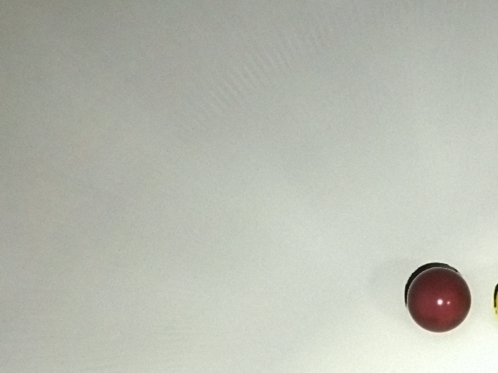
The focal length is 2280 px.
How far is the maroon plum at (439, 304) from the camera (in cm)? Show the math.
Physical size ≈ 5.1 cm
Edge pixels: (439, 267), (439, 332)
Size in the image = 332 - 267 = 65 px
Depth = focal length * physical size / size in the image = 2280 * 5.1 / 65 = 178.9 cm
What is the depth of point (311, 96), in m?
1.88
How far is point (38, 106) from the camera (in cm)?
193.6
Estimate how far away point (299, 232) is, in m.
1.86
